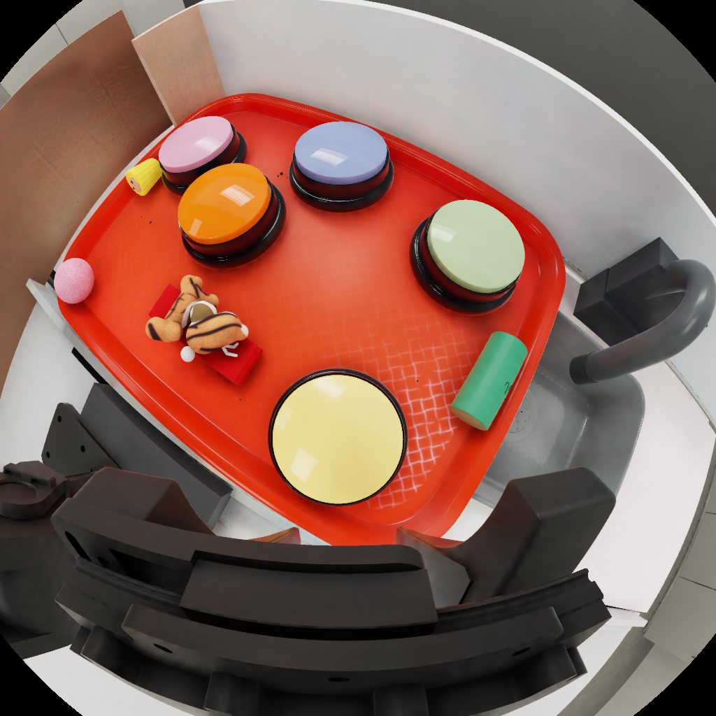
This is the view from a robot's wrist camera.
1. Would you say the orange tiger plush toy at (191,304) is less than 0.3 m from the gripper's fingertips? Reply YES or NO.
YES
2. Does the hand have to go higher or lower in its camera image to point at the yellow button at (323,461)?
up
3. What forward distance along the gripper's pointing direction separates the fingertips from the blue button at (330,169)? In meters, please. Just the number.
0.12
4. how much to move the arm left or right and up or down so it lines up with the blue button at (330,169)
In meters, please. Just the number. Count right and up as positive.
-0.01, +0.19
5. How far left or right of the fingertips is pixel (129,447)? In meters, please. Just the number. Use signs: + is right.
-0.16
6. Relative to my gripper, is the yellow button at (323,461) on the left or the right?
left
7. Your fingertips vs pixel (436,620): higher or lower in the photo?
higher
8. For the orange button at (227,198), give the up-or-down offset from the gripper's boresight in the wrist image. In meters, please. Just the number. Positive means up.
+0.17
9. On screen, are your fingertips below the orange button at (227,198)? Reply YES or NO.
YES
